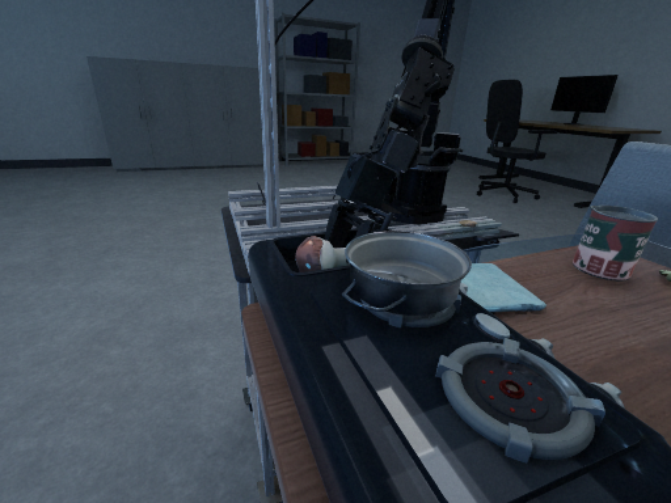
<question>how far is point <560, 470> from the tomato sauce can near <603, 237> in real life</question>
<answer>37.6 cm.</answer>
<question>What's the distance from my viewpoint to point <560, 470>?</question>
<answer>15.6 cm.</answer>
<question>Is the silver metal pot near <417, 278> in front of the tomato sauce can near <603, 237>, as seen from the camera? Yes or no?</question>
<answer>Yes.</answer>
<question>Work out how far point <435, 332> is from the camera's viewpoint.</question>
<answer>24.8 cm.</answer>
